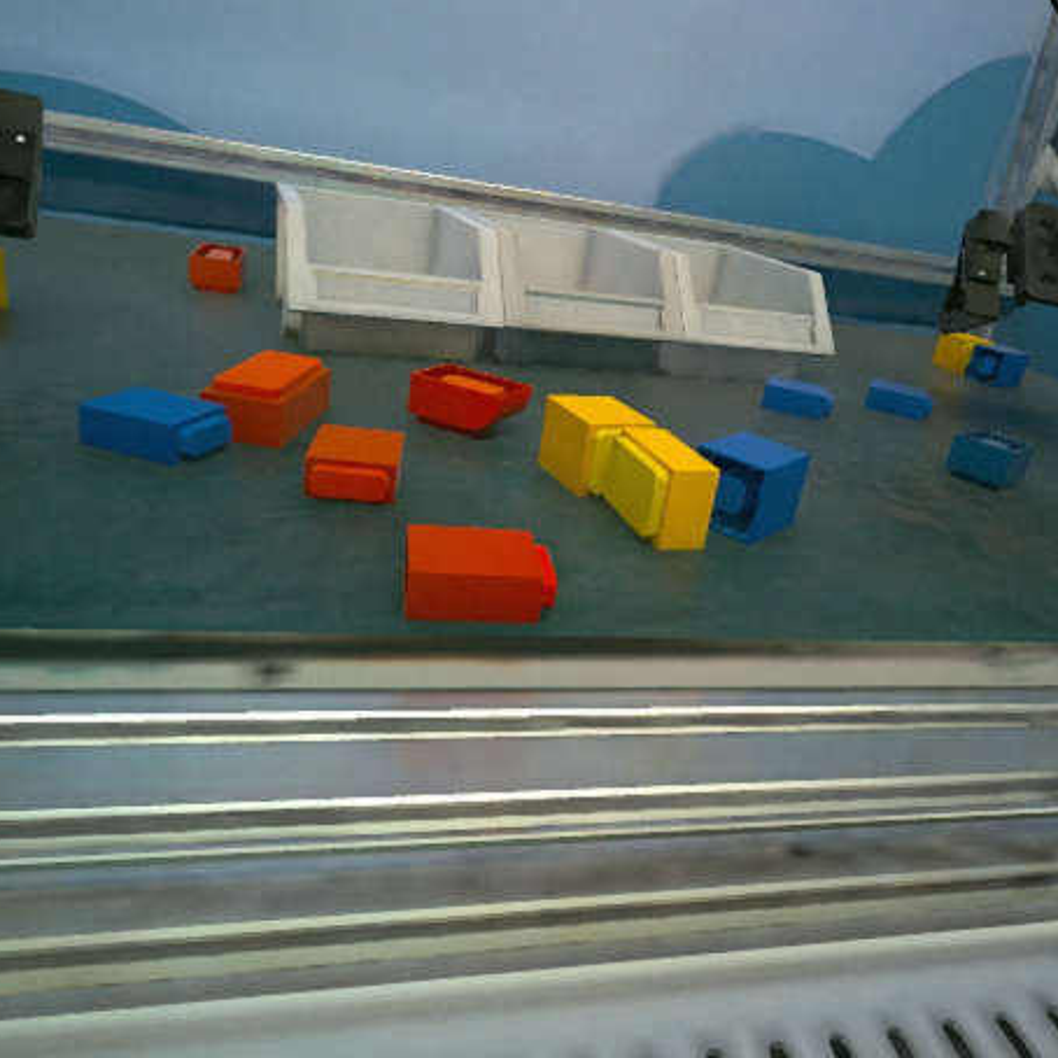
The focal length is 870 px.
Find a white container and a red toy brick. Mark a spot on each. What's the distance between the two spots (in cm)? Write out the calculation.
White container: at (436, 292), depth ≈ 50.8 cm
Red toy brick: at (495, 569), depth ≈ 25.0 cm
Gap in the image plane ≈ 15.7 cm
Depth gap = 50.8 − 25.0 = 25.8 cm
Distance = √(gap in the image plane² + depth gap²) = √(15.7² + 25.8²) = 30.2 cm
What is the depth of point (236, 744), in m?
0.191
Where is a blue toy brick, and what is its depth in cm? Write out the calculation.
Location: (993, 474)
Opposite edges: (951, 447), (1025, 472)
Apparent size = √((1025 − 951)² + (472 − 447)²) = 78 px
Real size ≈ 4.3 cm
Depth = focal length × real size / apparent size = 870 × 4.3 / 78 = 48.0 cm
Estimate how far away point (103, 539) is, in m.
0.262
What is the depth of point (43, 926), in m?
0.144
